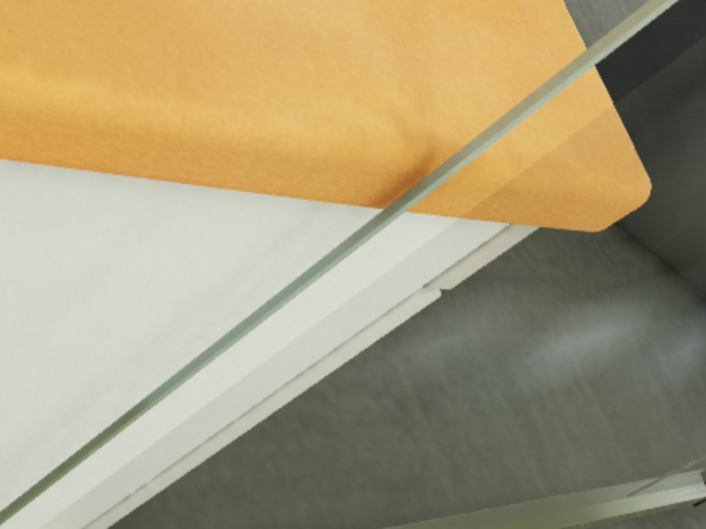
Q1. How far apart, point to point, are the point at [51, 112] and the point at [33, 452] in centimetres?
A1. 30.2

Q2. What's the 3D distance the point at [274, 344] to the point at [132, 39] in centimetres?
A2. 24.3

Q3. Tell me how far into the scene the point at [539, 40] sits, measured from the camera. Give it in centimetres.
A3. 54.3

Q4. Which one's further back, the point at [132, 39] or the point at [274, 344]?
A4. point at [274, 344]

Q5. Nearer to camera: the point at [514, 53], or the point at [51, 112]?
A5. point at [51, 112]

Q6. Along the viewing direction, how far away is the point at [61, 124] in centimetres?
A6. 35.1

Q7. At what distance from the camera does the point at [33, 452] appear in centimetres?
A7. 61.2

